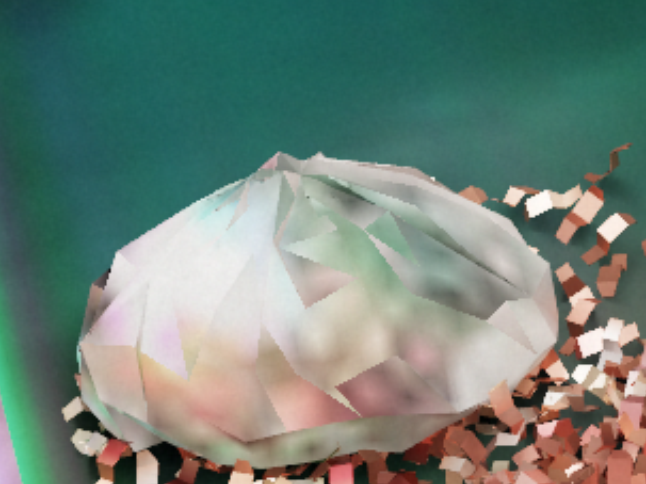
<question>Okay, the spot at <150, 58> versus the spot at <197, 278>: which one's closer to the camera?
(A) the spot at <197, 278> (B) the spot at <150, 58></question>
<answer>A</answer>
<question>Okay, the spot at <124, 421> versus the spot at <291, 120>: which one's closer to the camera?
(A) the spot at <124, 421> (B) the spot at <291, 120></question>
<answer>A</answer>
<question>Okay, the spot at <150, 94> versus the spot at <401, 180>: which one's closer to the camera?
(A) the spot at <150, 94> (B) the spot at <401, 180></question>
<answer>B</answer>
